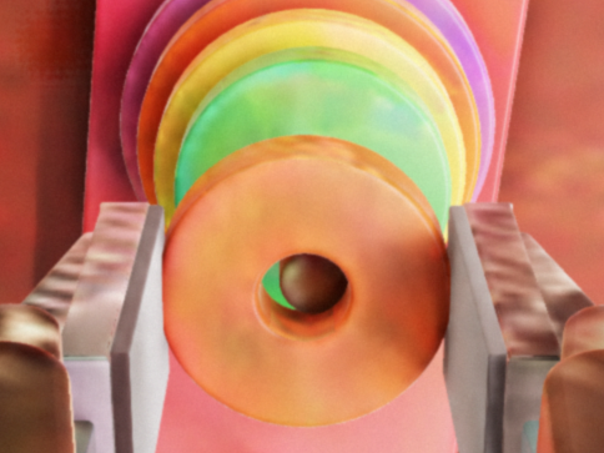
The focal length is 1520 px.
Prompt: How long would a straight line from the orange hanoi block near (343, 186) to the surface at (366, 347) be in cm?
Response: 1.8 cm

Prompt: What depth does the camera see the surface at (246, 194) at in cm?
Response: 15.1 cm

Prompt: Say the depth of the orange hanoi block near (343, 186). Give it in cm.
Response: 15.0 cm

Prompt: the depth at the surface at (366, 347) in cm?
Response: 15.7 cm

Prompt: Between the surface at (19, 297) and the surface at (272, 412), which is further from where the shot was taken?
Response: The surface at (19, 297)

